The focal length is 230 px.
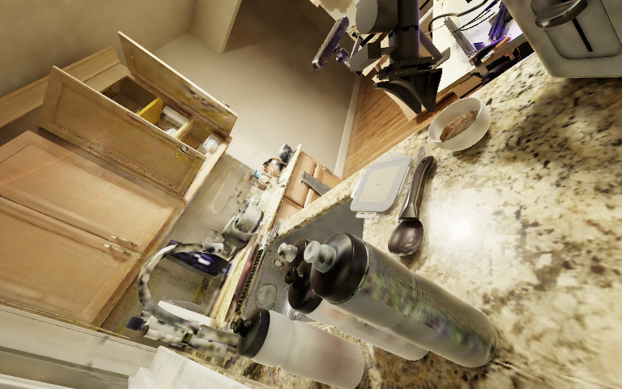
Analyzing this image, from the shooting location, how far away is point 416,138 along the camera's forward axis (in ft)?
2.06

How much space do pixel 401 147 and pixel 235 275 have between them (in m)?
1.20

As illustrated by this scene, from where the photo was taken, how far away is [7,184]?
110.1 centimetres

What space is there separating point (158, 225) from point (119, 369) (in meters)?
0.70

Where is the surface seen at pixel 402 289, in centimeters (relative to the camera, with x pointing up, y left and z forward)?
(-9.0, -8.6, 21.8)

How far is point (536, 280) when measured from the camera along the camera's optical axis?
10.96 inches

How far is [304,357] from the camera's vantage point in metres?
0.35

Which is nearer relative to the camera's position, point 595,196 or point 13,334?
point 595,196

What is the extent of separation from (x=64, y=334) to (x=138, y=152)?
3.021 feet

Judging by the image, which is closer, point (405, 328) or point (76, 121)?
point (405, 328)

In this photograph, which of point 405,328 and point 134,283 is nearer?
point 405,328

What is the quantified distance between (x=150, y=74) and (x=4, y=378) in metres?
1.79

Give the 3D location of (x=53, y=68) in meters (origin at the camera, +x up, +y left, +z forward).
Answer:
(0.619, 1.268, 1.136)

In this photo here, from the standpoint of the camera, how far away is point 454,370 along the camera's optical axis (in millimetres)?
297

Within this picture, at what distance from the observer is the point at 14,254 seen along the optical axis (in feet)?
3.37

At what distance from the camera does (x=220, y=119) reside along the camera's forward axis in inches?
70.01

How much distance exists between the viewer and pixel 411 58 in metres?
0.43
